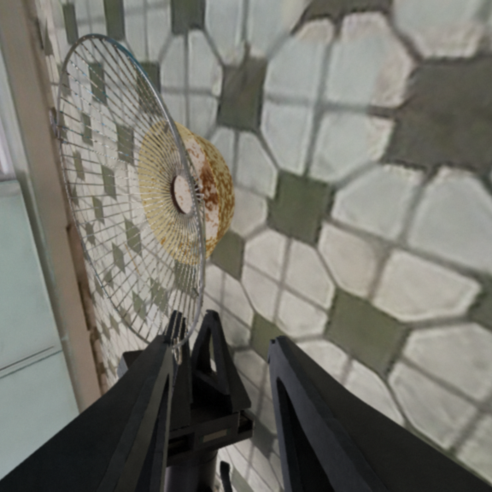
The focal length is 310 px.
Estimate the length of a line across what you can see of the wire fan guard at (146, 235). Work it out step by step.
Physical size ≈ 20.0 cm
Endpoints: (89, 34), (181, 356)
Size in the image = √((181 - 89)² + (356 - 34)²) = 335 px
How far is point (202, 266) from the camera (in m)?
0.149
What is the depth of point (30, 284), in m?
0.594
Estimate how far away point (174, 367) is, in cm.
23.8
